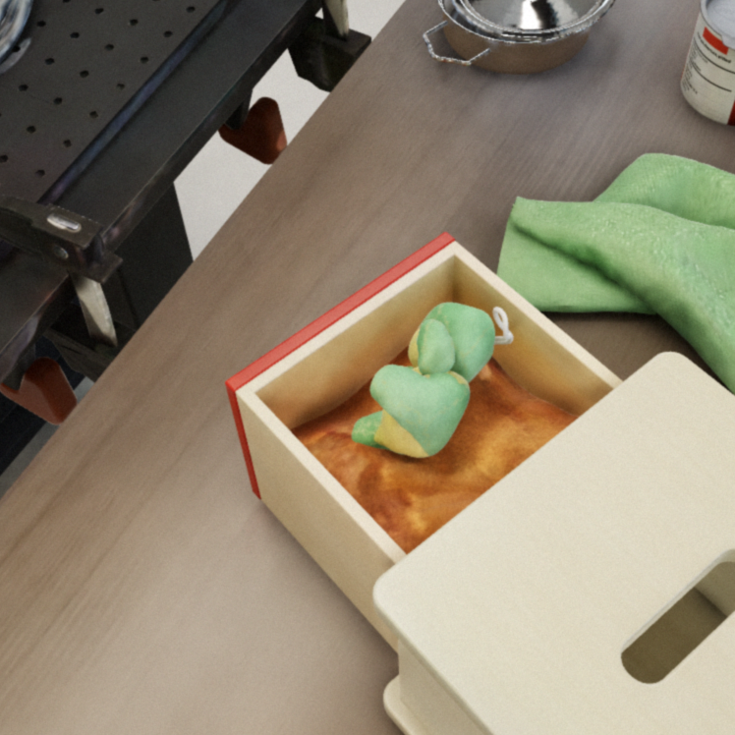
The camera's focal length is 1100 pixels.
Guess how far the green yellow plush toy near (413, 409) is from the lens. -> about 38.9 centimetres
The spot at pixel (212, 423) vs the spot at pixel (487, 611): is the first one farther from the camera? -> yes
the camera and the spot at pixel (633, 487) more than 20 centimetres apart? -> yes
